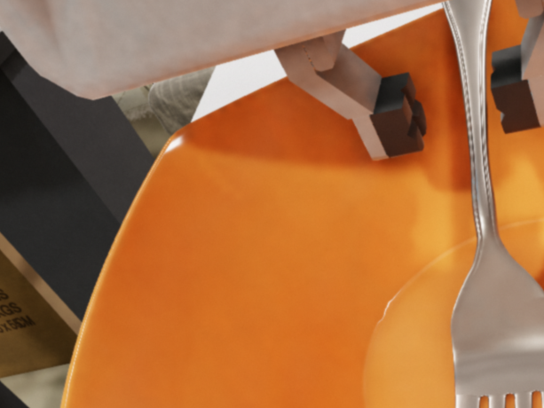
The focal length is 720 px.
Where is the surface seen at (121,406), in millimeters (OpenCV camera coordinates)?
(-32, 44, 160)

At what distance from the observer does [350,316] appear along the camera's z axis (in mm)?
203

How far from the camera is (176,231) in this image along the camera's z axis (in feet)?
0.673

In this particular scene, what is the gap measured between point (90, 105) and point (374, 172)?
27.01 inches

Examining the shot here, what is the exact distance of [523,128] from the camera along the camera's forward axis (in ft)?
0.601

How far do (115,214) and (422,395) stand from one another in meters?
0.697

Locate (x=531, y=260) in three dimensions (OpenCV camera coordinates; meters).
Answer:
(0.073, 0.016, 0.195)

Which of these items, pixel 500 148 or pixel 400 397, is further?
pixel 500 148

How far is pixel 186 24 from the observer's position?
0.176 m

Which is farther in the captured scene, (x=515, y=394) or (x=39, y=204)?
(x=39, y=204)

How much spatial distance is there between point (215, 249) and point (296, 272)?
2.4 cm

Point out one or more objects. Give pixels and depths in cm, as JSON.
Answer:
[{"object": "silver fork", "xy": [519, 320], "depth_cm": 17.1}]

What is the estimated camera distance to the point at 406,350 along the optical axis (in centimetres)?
19.1

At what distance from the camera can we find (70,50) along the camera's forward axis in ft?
0.625

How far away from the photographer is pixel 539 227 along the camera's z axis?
20.3 cm

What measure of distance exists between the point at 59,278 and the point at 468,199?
30.35 inches

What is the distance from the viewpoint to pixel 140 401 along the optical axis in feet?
0.535

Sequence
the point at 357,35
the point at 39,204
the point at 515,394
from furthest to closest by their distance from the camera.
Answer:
1. the point at 39,204
2. the point at 357,35
3. the point at 515,394
